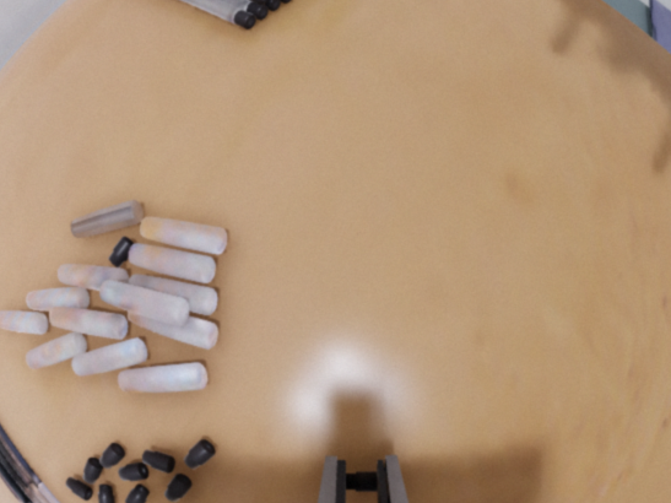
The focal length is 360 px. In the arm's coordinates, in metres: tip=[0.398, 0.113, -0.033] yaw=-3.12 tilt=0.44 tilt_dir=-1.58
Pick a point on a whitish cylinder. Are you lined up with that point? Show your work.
Whitish cylinder: pixel (135, 380)
Where the gripper would land: (359, 460)
Gap right in the image ≈ -0.087 m
Gap up in the image ≈ 0.028 m
Image right, in the arm's axes = (cos(yaw), sin(yaw)) = (cos(-3.12), sin(-3.12)) = (-1.000, -0.022)
Image up, in the arm's axes = (-sin(yaw), cos(yaw)) = (0.022, -1.000)
Move = gap right · image right + gap up · image up = -0.087 · (-1.000, -0.022) + 0.028 · (0.022, -1.000) = (0.088, -0.026) m
Goal = tip + move = (0.398, 0.113) + (0.088, -0.026) = (0.486, 0.087) m
Distance to move = √(0.088² + (-0.026)²) = 0.092 m
Lined up (within 0.02 m)? 0.092 ≥ 0.02, so no
